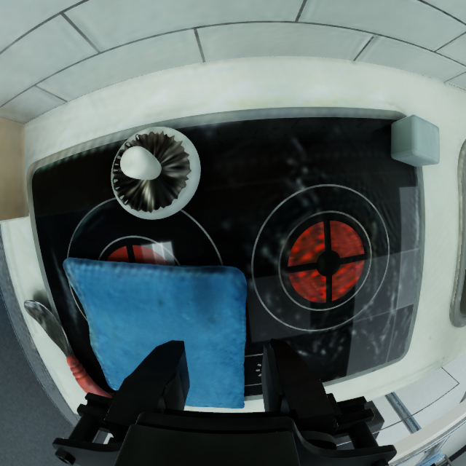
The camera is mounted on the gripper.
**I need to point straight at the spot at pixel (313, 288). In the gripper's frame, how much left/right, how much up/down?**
You'd move 51 millimeters to the right and 19 millimeters up.

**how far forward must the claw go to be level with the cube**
19 millimeters more.

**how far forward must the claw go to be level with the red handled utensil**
36 millimeters more.

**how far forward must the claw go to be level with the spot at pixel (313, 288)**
36 millimeters more.

